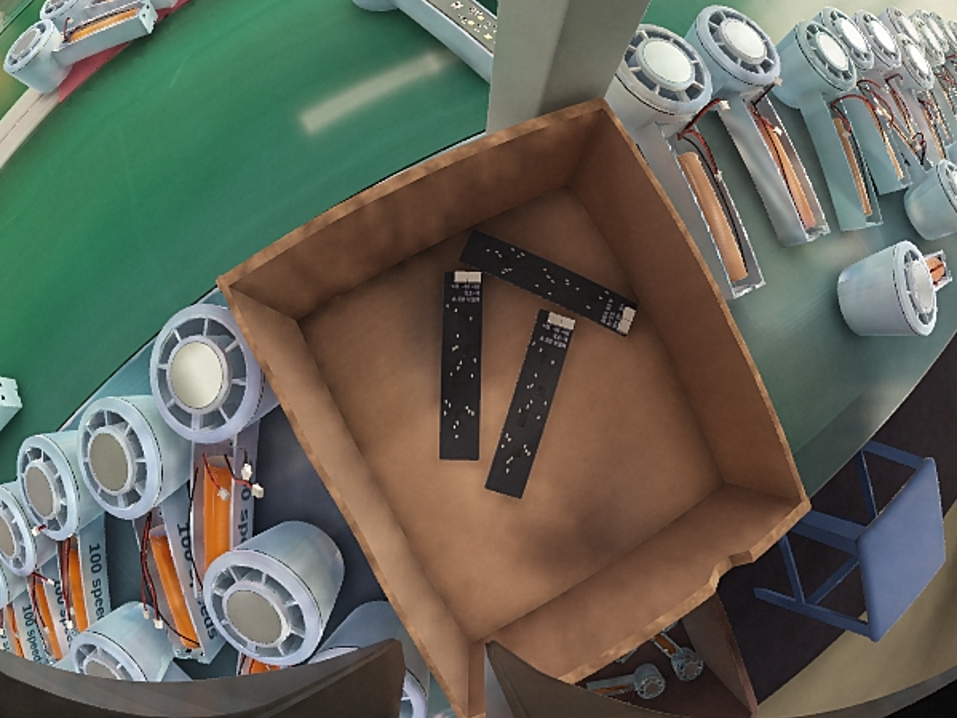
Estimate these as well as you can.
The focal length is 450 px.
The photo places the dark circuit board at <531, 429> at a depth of 0.221 meters.
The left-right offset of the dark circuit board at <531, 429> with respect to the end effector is 0.034 meters to the right.
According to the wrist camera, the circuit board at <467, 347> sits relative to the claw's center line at 0.034 meters up.
